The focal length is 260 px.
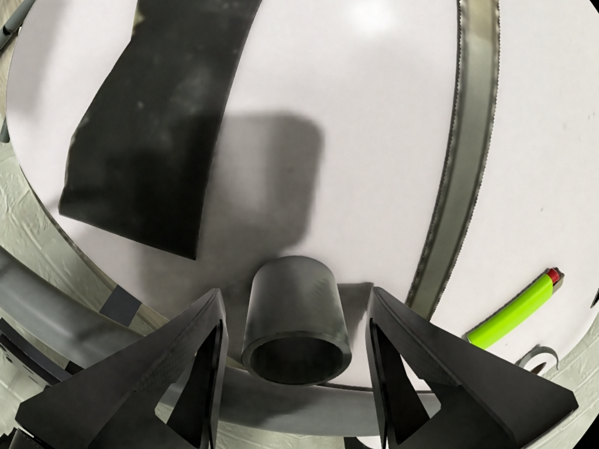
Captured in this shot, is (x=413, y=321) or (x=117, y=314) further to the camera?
(x=117, y=314)

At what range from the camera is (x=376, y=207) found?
3.36 inches

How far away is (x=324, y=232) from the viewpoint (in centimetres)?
8.9

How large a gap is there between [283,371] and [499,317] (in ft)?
0.427

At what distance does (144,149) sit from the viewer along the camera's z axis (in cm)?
7.1

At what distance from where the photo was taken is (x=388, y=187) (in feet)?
0.269

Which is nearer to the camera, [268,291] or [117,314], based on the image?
[268,291]

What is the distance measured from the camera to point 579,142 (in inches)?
2.79

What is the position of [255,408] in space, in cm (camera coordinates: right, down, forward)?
(-2.2, 9.1, 10.5)

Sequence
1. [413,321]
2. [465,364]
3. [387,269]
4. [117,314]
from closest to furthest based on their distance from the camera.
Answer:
[465,364]
[413,321]
[387,269]
[117,314]

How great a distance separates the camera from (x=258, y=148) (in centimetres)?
7.5

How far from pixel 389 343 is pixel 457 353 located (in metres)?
0.040

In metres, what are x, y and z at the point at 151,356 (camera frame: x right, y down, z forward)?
(-0.034, 0.030, 0.047)

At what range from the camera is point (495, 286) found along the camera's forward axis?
0.109m

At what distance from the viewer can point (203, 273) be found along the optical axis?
3.80 inches

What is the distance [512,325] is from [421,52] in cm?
15.8

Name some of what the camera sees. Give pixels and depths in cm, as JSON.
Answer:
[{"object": "short grey pipe ring", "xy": [279, 354], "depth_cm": 8.6}, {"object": "green lighter", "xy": [510, 319], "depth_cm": 11.1}, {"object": "hacksaw blade", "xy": [477, 75], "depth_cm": 6.1}, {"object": "grey curved pipe segment", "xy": [550, 351], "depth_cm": 14.7}, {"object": "black irregular scrap", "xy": [137, 148], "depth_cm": 7.1}]

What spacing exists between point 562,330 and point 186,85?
0.375 meters
